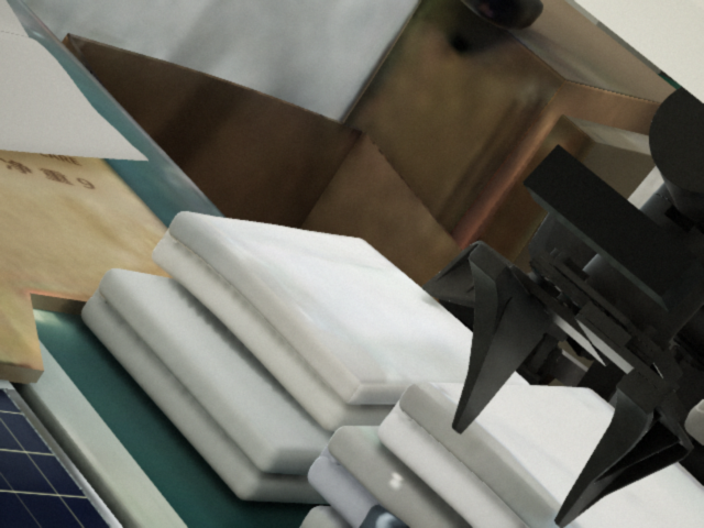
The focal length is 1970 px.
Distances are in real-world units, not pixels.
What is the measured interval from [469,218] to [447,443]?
3.590 ft

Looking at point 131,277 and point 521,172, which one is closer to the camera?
point 131,277

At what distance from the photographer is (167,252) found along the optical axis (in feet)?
4.27

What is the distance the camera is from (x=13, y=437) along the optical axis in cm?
107.5

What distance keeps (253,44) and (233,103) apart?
0.297 feet

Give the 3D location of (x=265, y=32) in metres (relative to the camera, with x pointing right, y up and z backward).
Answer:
(-0.091, 0.243, -2.066)

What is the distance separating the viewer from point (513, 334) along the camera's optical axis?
1033 mm

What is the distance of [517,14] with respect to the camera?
2146 mm

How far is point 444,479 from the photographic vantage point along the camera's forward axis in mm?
1097

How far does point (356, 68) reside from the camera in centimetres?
218.2

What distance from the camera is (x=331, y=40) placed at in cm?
213.2

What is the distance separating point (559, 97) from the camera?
2132 millimetres

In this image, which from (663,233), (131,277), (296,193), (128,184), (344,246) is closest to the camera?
(663,233)

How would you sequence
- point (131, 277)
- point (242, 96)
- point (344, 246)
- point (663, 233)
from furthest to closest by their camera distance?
point (242, 96) > point (344, 246) > point (131, 277) > point (663, 233)

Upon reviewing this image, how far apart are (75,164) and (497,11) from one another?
75.3 centimetres

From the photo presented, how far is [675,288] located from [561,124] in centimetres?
127.0

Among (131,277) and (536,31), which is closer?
(131,277)

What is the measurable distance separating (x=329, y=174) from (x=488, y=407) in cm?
105.2

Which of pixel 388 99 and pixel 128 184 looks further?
pixel 388 99

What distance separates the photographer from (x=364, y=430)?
1.14 meters

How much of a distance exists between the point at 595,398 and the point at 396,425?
23.5 centimetres

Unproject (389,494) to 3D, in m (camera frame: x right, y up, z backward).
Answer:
(0.021, -0.129, -1.104)

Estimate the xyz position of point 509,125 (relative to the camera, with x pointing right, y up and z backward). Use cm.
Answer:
(17.2, 15.0, -214.6)
